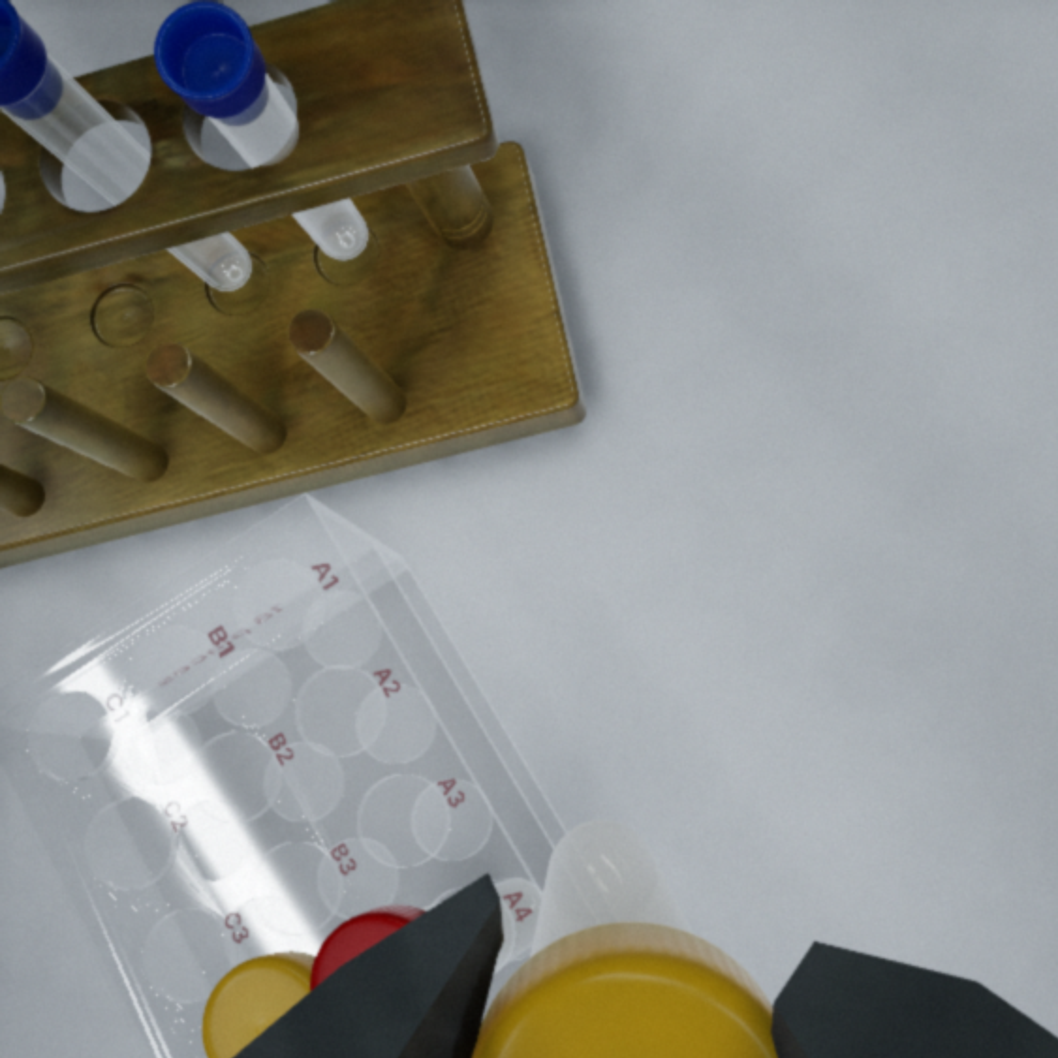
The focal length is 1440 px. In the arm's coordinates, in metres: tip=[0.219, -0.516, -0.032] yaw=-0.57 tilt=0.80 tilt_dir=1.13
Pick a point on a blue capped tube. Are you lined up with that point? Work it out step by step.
Blue capped tube: pixel (76, 126)
Where the gripper would land if lowered straight down: (688, 944)
Offset right in the image ≈ -0.116 m
Offset up in the image ≈ 0.137 m
Image right, in the arm's axes = (cos(yaw), sin(yaw)) = (cos(-0.57), sin(-0.57)) = (0.842, -0.540)
Image up, in the arm's axes = (-sin(yaw), cos(yaw)) = (0.540, 0.842)
Move = offset right · image right + offset up · image up = -0.116 · (0.842, -0.540) + 0.137 · (0.540, 0.842) = (-0.024, 0.178) m
New position = tip + move = (0.219, -0.516) + (-0.024, 0.178) = (0.195, -0.338) m
Distance to move = √((-0.024)² + 0.178²) = 0.180 m
Lined up (within 0.02 m)? 0.180 ≥ 0.02, so no
